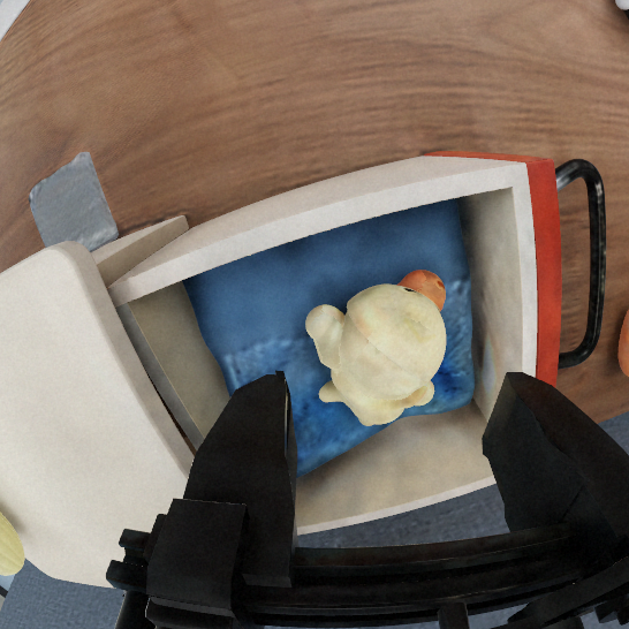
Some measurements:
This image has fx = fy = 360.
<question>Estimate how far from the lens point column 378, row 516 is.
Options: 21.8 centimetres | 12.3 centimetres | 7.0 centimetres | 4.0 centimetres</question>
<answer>12.3 centimetres</answer>
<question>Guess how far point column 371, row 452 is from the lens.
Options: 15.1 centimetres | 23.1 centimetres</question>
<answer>15.1 centimetres</answer>
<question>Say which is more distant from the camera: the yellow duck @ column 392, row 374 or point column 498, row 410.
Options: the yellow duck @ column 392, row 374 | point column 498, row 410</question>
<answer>the yellow duck @ column 392, row 374</answer>
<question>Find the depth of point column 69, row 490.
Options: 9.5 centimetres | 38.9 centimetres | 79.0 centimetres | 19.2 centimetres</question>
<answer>9.5 centimetres</answer>
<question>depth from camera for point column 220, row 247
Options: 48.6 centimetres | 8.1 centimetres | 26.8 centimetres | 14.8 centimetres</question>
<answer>8.1 centimetres</answer>
